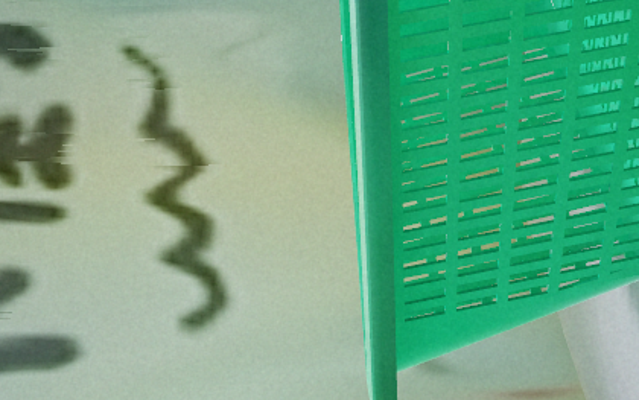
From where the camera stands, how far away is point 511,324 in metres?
0.363

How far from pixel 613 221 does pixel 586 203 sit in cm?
1.4

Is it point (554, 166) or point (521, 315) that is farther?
point (521, 315)

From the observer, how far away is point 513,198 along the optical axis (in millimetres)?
328

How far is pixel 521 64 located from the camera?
0.299 meters

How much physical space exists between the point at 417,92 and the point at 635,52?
63 millimetres

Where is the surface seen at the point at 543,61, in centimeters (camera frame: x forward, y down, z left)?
(30.0, -3.8, -6.2)

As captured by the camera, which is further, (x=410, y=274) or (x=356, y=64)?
(x=410, y=274)

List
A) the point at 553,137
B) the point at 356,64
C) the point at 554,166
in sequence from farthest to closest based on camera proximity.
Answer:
1. the point at 553,137
2. the point at 554,166
3. the point at 356,64

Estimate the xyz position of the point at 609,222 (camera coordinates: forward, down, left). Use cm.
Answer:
(34.3, 0.7, -9.1)

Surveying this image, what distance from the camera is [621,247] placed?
35.0 centimetres

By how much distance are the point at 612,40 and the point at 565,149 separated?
0.114m

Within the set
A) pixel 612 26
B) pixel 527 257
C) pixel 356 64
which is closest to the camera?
pixel 356 64

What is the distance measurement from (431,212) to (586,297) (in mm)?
74

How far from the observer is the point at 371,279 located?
1.038 ft

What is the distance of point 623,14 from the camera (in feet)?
1.311

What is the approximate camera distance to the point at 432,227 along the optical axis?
0.327 m

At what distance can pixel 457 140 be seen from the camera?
1.016 feet

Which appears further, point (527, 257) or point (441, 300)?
point (527, 257)

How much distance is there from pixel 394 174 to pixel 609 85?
152 millimetres

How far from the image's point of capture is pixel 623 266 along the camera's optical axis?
0.356m

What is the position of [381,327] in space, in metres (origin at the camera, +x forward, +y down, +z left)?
(0.328, 0.039, -0.019)

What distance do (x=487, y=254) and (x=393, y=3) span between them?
97mm
